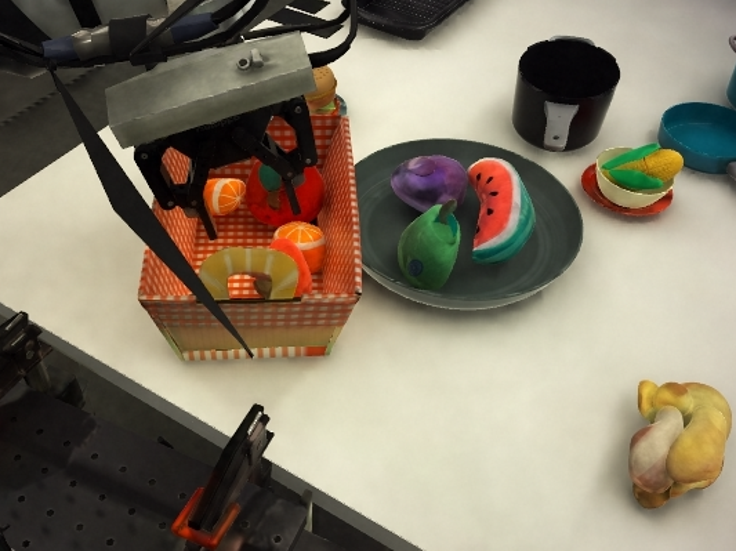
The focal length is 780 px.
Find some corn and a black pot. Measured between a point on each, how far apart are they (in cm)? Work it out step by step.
Corn: pixel (660, 169), depth ≈ 80.7 cm
Black pot: pixel (543, 108), depth ≈ 88.0 cm
Gap across the image ≈ 12.7 cm
Depth gap = 88.0 − 80.7 = 7.3 cm
Straight-line distance = √(gap across the image² + depth gap²) = √(12.7² + 7.3²) = 14.6 cm
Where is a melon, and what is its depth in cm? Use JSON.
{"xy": [514, 225], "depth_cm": 73.3}
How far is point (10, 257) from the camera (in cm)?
78.8
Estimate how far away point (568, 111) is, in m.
0.855
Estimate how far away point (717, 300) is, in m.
0.755
